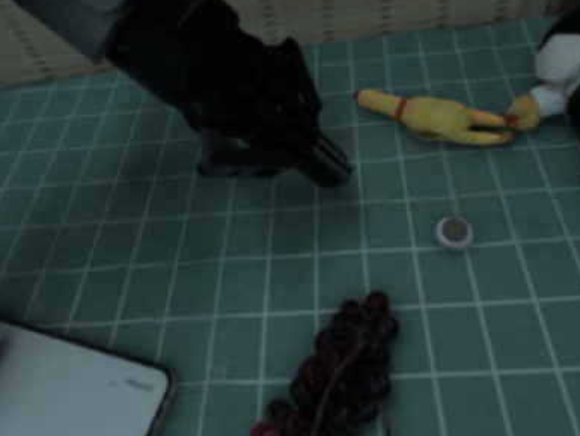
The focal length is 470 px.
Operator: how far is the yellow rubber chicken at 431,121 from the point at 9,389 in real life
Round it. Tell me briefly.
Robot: Best guess: 38cm.
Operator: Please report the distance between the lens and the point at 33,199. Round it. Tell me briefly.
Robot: Around 46cm.
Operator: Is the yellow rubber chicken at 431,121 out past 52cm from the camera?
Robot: No
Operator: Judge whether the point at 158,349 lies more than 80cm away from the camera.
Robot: No
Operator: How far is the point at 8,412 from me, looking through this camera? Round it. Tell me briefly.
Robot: Around 34cm.
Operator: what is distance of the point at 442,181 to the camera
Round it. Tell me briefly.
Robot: That's 40cm.
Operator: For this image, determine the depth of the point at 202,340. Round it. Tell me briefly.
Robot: The camera is 36cm from the point at 202,340.
